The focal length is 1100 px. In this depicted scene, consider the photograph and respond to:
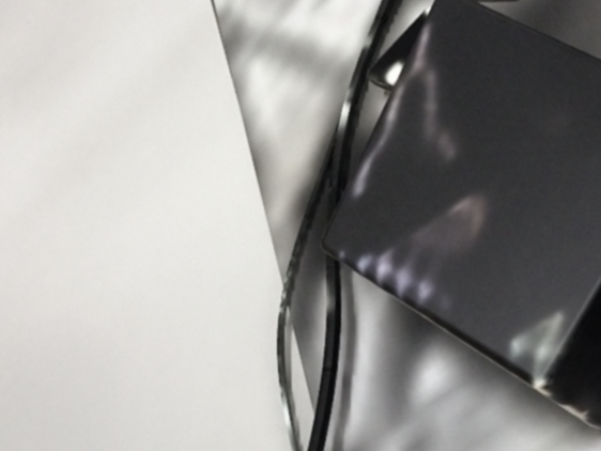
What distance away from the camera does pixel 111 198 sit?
54.0cm

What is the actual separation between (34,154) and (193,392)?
0.722 ft

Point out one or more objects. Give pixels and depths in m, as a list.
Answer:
- black rectangular box (519,131): 0.333 m

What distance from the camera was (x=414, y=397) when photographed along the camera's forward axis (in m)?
0.37

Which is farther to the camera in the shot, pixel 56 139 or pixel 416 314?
pixel 56 139

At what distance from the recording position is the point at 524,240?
0.32 m

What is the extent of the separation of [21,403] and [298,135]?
180 mm

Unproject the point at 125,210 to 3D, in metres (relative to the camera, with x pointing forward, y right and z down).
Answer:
(0.528, -0.083, -0.007)

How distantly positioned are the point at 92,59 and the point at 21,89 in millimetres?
62

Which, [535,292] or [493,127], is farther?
[493,127]

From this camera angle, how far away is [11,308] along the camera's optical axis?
55.3cm

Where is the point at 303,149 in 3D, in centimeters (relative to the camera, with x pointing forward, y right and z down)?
(46.1, 0.1, -3.2)

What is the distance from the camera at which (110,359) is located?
0.48 m

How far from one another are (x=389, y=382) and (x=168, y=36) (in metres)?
0.27

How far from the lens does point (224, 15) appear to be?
1.787 ft

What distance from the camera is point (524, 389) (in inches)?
13.50

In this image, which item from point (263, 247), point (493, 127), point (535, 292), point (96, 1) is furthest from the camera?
point (96, 1)

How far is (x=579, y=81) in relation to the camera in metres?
0.33
